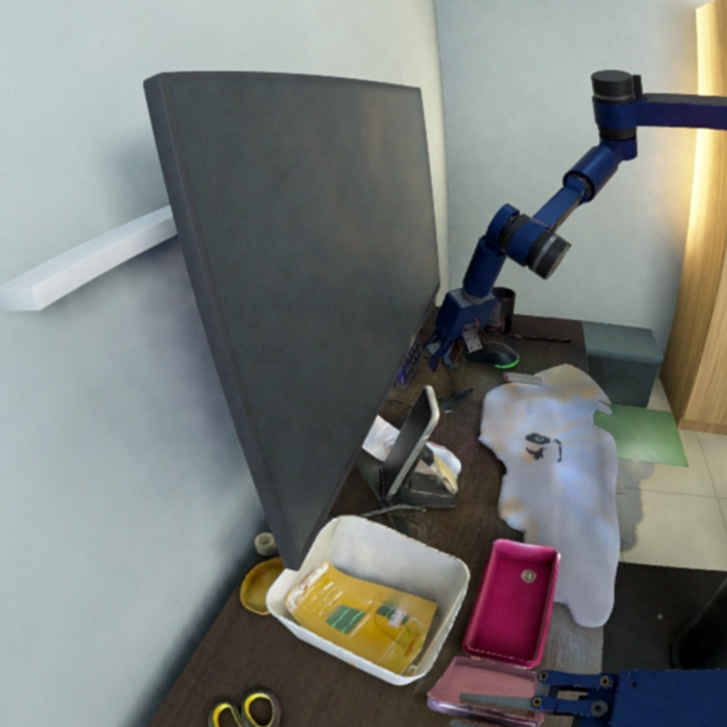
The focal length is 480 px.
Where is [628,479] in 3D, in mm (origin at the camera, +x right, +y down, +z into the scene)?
(1042, 435, 1665)

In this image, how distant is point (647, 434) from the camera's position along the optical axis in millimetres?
1871

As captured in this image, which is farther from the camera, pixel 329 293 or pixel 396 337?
pixel 396 337

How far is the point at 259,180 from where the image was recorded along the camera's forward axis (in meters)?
0.336

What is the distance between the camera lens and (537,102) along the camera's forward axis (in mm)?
1860

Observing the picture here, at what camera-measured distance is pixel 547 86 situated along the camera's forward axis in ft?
5.930

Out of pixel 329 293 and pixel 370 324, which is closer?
pixel 329 293

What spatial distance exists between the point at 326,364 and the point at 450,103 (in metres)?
1.981

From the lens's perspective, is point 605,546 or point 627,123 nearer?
point 605,546

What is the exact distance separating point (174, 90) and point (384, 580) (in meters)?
0.546

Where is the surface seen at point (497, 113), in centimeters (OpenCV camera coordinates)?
(60.8, -113.5, 194.5)

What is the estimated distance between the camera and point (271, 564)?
1.945 ft

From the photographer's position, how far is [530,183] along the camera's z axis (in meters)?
2.060

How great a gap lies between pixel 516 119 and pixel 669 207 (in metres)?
0.815

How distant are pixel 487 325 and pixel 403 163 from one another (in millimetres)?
515

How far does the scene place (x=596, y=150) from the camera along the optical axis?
692 millimetres

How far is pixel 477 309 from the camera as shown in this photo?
0.766 metres

